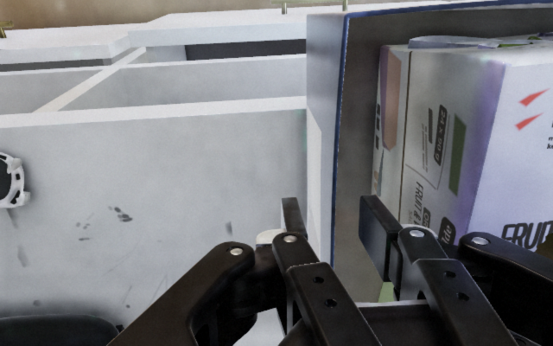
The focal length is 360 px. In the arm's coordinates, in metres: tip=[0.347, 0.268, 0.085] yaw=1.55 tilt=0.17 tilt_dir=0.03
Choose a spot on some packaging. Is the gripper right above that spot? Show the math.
Packaging: at (439, 40)
Spot straight below the gripper: (299, 123)
Gap right in the picture ≈ 0.093 m
Gap up in the picture ≈ 0.059 m
Picture right, in the arm's axes = (cos(yaw), sin(yaw)) = (cos(1.55), sin(1.55)) = (0.021, 1.000)
Picture up, in the arm's axes = (-sin(yaw), cos(yaw)) = (-1.000, 0.021)
Move = gap right × picture right + gap up × picture up = 0.093 × (0.021, 1.000) + 0.059 × (-1.000, 0.021) = (-0.057, 0.094) m
Target = tip + move = (0.347, 0.268) + (-0.057, 0.094) = (0.290, 0.362) m
Distance to move = √((-0.057)² + 0.094²) = 0.110 m
Lined up (within 0.02 m)? 0.110 ≥ 0.02, so no
